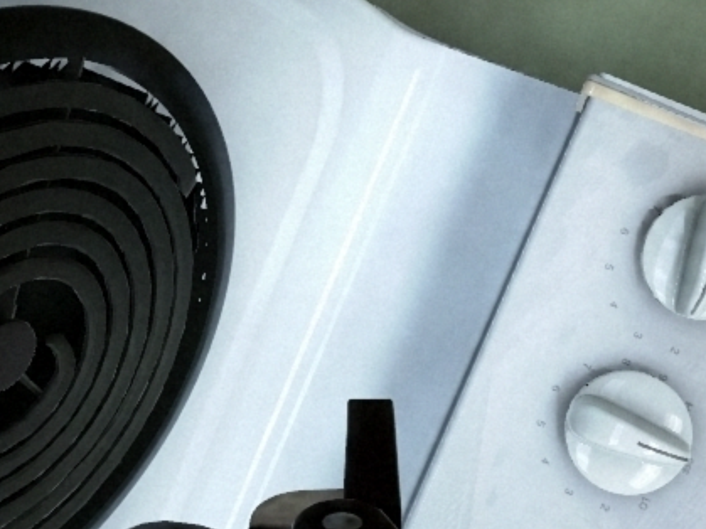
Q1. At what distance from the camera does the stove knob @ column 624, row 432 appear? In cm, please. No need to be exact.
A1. roughly 40 cm

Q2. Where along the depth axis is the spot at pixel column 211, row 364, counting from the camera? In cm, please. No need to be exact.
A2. roughly 48 cm

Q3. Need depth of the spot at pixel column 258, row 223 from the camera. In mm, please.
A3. roughly 470 mm

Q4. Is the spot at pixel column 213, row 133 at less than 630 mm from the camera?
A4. yes

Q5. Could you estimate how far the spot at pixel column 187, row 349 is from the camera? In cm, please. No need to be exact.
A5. roughly 46 cm

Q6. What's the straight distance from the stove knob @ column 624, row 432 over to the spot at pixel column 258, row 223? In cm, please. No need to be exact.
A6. roughly 18 cm

